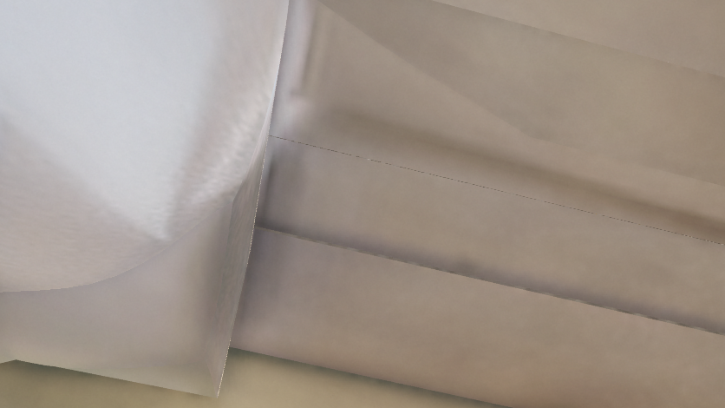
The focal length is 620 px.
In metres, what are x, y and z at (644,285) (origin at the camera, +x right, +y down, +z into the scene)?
(0.064, 0.018, 0.138)

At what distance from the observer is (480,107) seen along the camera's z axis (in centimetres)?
11.6

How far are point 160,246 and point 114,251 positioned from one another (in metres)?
0.010

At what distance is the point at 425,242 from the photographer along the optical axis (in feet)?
0.450

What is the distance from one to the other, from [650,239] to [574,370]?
0.140ft

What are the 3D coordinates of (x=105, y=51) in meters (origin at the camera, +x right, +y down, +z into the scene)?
(-0.032, -0.019, 0.076)

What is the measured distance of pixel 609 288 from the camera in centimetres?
14.0

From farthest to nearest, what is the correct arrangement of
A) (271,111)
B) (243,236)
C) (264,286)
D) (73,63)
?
(264,286) → (243,236) → (271,111) → (73,63)

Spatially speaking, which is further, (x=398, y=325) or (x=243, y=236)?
(x=398, y=325)

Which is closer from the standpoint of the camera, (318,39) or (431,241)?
(318,39)

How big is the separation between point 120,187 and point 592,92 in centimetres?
8.4

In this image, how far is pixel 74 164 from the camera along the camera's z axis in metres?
0.091

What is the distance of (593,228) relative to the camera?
13.0 centimetres

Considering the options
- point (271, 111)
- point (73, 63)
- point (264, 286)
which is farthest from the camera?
point (264, 286)

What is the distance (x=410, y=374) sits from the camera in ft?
0.530

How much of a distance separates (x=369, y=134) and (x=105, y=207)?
50mm

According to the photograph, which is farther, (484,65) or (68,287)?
(68,287)

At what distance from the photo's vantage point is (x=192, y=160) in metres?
0.105

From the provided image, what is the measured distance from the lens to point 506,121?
0.385 ft

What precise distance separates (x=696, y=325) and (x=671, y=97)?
63mm

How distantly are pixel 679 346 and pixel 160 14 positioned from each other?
13.5cm

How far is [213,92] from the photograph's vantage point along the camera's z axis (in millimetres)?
93

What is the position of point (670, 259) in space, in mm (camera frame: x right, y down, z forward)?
(67, 12, 133)
